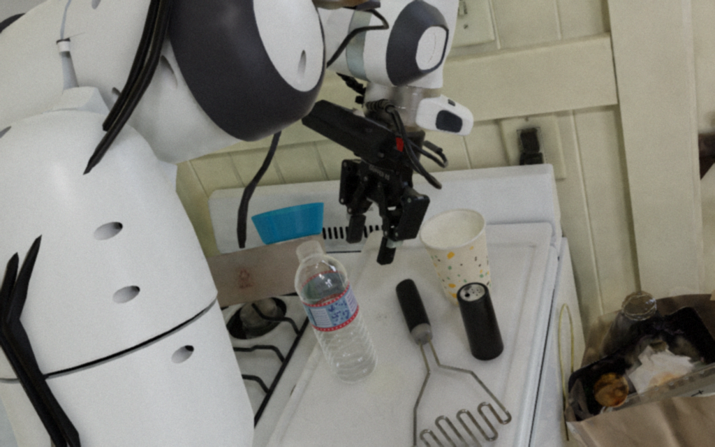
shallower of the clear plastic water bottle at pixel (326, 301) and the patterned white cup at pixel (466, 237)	the clear plastic water bottle
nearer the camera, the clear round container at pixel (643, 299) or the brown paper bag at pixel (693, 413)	the brown paper bag
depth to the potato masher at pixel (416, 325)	37 in
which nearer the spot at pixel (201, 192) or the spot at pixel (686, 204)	the spot at pixel (686, 204)
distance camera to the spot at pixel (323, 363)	38 in
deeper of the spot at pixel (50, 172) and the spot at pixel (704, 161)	the spot at pixel (704, 161)
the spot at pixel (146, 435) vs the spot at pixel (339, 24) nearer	the spot at pixel (146, 435)
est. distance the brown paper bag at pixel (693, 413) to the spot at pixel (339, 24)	23 in
